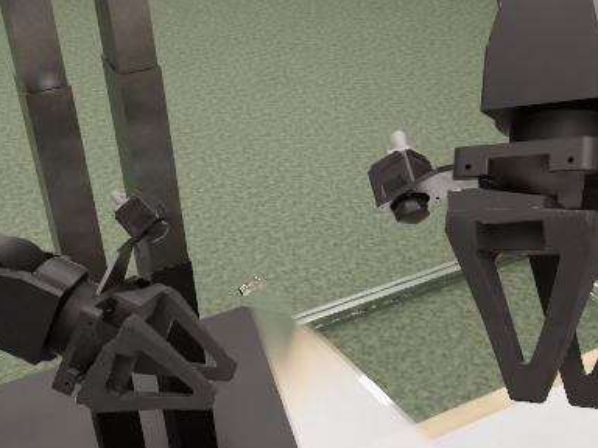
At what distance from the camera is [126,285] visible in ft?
2.083

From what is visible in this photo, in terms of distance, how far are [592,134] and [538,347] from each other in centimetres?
9.2

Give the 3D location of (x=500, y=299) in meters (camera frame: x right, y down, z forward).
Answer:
(0.083, 0.031, 0.352)

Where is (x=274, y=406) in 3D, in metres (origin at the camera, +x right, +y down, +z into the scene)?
(-0.036, 0.276, 1.321)

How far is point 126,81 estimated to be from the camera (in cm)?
90.4

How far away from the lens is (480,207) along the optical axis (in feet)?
1.142

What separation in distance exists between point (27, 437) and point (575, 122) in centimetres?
113.3

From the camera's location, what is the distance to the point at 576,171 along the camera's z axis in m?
0.325

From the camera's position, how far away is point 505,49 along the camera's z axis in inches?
14.56

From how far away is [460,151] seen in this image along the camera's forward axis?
0.359 metres

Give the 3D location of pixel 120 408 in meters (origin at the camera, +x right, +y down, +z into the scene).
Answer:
(-0.118, 0.123, 0.586)

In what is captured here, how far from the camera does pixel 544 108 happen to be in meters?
0.358

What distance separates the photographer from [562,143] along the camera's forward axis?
1.079 ft

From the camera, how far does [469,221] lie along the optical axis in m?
0.349
